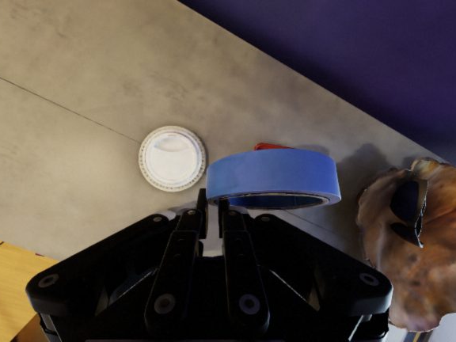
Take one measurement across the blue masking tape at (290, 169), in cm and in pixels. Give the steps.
Real size ≈ 8.2 cm
Opposite edges: (206, 179), (337, 179)
Size in the image = 337 − 206 = 131 px
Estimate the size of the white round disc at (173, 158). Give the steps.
Real size ≈ 10.3 cm
Opposite edges: (138, 158), (205, 158)
Size in the image = 205 − 138 = 67 px
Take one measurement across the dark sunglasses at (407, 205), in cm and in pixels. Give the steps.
Real size ≈ 10.4 cm
Opposite edges: (405, 240), (409, 181)
Size in the image = √((409 − 405)² + (240 − 181)²) = 59 px
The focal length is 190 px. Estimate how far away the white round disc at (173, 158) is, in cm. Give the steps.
Distance from the camera = focal length × real size / size in the image = 190 × 10.3 / 67 = 29.2 cm
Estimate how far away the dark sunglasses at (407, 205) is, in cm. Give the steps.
Distance from the camera = focal length × real size / size in the image = 190 × 10.4 / 59 = 33.5 cm
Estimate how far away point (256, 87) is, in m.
0.322
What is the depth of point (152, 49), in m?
0.298
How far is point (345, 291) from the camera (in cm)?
6.5
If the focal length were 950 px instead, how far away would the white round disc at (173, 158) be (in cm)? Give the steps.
Distance from the camera = focal length × real size / size in the image = 950 × 10.3 / 67 = 146.0 cm
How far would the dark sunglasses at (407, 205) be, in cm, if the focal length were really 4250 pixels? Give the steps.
Distance from the camera = focal length × real size / size in the image = 4250 × 10.4 / 59 = 749.2 cm
